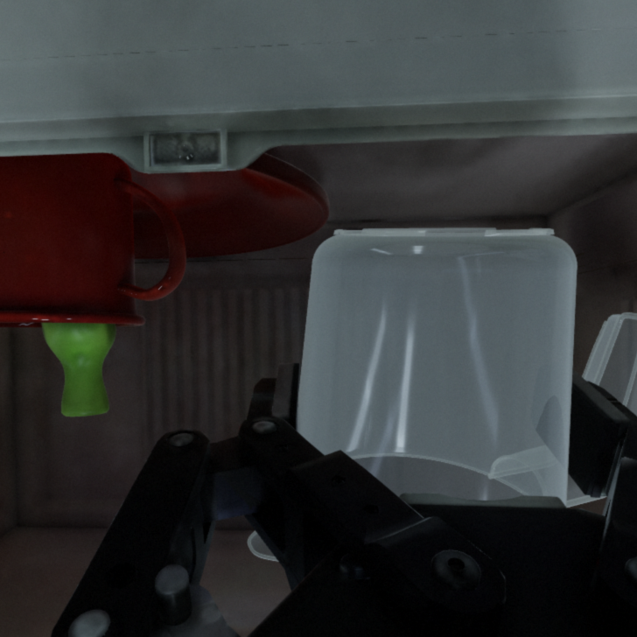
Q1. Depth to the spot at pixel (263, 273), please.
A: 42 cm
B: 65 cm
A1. A

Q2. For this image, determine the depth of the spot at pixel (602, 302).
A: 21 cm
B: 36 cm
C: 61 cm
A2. B

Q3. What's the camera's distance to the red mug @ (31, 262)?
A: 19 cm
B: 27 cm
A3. A

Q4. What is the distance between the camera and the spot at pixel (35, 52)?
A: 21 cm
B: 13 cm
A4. B

